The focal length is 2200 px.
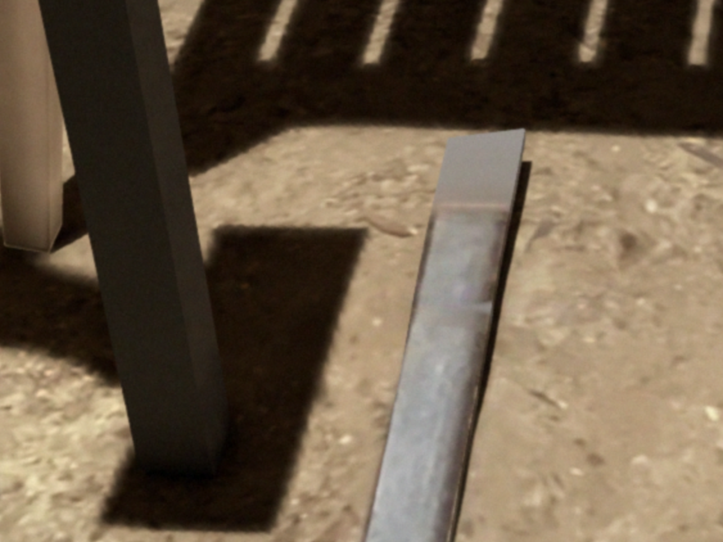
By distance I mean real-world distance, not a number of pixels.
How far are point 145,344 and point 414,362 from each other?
0.530ft

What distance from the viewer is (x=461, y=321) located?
4.049 feet

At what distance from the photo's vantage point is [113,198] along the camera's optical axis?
1.071 metres

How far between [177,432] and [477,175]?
276 mm

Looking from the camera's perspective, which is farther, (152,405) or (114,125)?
(152,405)

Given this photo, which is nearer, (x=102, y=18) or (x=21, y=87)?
(x=102, y=18)

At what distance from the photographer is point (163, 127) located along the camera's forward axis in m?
1.061

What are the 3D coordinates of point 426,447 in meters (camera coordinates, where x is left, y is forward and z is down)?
(-0.035, 1.160, 0.093)

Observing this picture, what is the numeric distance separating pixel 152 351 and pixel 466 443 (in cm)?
17.3

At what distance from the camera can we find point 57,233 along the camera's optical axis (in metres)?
1.376

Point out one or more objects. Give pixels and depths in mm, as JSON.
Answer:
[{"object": "grey bar", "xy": [444, 310], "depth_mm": 1243}]

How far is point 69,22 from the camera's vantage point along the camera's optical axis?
100.6 centimetres

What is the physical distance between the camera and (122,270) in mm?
1101

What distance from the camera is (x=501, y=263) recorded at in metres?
1.282

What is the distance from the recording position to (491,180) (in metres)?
1.331

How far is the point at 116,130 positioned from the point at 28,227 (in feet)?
1.064

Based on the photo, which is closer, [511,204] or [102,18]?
[102,18]

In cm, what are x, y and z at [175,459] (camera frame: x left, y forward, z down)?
(10.1, 118.5, 10.2)
